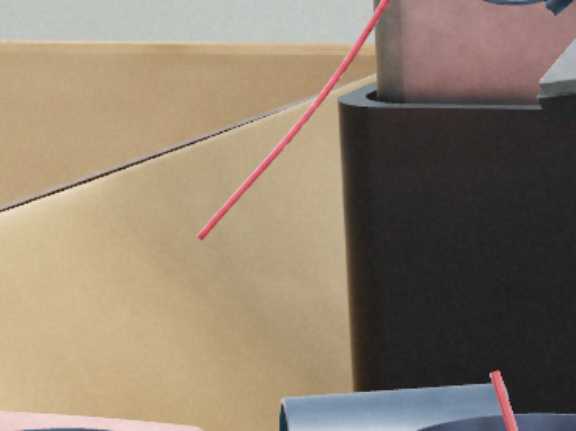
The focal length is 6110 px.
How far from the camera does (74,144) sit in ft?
7.314

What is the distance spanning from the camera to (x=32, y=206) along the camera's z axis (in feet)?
6.156

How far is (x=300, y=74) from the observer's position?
2.188 metres

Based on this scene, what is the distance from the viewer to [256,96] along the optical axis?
2196 millimetres

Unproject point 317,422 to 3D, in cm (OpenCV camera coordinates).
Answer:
(0.7, 4.8, 142.8)

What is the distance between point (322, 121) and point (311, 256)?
7.7 centimetres

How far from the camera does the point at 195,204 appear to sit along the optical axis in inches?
76.79

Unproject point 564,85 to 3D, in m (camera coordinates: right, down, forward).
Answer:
(0.061, -0.029, 1.351)

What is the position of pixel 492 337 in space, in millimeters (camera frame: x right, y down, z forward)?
(56, 33, 1662)

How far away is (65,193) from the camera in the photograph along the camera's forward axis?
6.220 ft

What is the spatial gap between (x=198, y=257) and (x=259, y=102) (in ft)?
0.888

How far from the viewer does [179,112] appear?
2.210 metres

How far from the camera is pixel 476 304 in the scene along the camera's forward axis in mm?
1662

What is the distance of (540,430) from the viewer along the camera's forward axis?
141.0 cm
